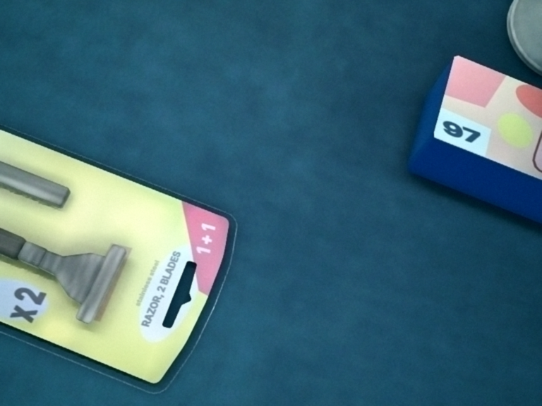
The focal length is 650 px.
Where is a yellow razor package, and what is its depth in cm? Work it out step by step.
Position in the image: (134, 252)
Edge pixels: (53, 343), (118, 176)
Size in the image = √((118 − 53)² + (343 − 176)²) = 179 px
Physical size ≈ 9.3 cm
Depth = focal length × physical size / size in the image = 650 × 9.3 / 179 = 33.8 cm
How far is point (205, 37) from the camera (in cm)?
39.4
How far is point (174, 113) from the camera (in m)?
0.377
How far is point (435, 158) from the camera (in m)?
0.352
